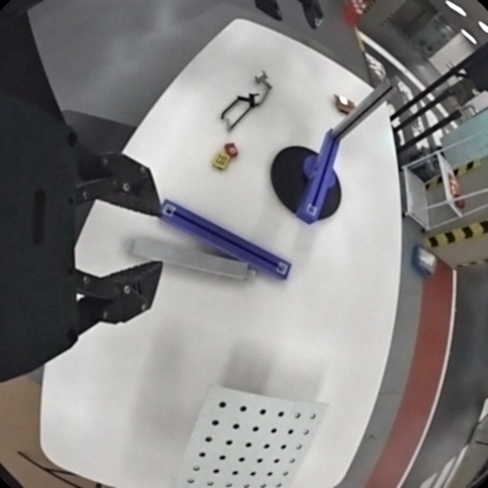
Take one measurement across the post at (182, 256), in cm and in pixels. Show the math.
Physical size ≈ 18.3 cm
Opposite edges: (123, 243), (255, 274)
Size in the image = √((255 − 123)² + (274 − 243)²) = 136 px
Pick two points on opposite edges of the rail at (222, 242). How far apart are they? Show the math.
Physical size ≈ 3.0 cm
Opposite edges: (219, 250), (229, 231)
Size in the image = √((229 − 219)² + (250 − 231)²) = 21 px
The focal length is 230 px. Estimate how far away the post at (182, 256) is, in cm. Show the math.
Distance from the camera = focal length × physical size / size in the image = 230 × 18.3 / 136 = 30.9 cm
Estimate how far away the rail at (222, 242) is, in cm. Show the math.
Distance from the camera = focal length × physical size / size in the image = 230 × 3.0 / 21 = 32.9 cm
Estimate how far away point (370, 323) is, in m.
0.386
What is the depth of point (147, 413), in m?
0.244
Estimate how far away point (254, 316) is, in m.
0.323
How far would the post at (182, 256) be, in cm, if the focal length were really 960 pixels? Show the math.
Distance from the camera = focal length × physical size / size in the image = 960 × 18.3 / 136 = 129.2 cm
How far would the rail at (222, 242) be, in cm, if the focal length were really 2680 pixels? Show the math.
Distance from the camera = focal length × physical size / size in the image = 2680 × 3.0 / 21 = 382.9 cm
